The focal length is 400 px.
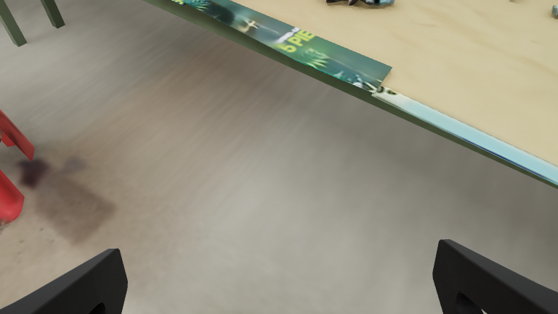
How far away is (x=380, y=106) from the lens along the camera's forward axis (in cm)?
35.6

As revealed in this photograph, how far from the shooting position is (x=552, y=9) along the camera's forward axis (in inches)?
14.84

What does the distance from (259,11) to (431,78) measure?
17.8 cm

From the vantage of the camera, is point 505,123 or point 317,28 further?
point 317,28

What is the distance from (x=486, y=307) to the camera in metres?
0.087

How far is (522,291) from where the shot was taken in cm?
7.6

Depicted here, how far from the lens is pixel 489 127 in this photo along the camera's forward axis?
28.1 cm

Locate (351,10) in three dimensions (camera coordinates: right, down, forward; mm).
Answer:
(71, -144, 391)

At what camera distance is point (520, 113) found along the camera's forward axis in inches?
11.44

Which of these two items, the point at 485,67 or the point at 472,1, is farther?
the point at 472,1

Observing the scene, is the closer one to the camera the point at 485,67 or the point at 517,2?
the point at 485,67

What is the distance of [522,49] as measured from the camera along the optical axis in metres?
0.345

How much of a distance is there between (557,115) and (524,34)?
0.359 ft

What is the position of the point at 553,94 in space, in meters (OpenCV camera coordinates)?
(0.211, -0.048, 0.305)

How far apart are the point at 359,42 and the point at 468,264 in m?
0.290

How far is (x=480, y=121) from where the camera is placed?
0.285m
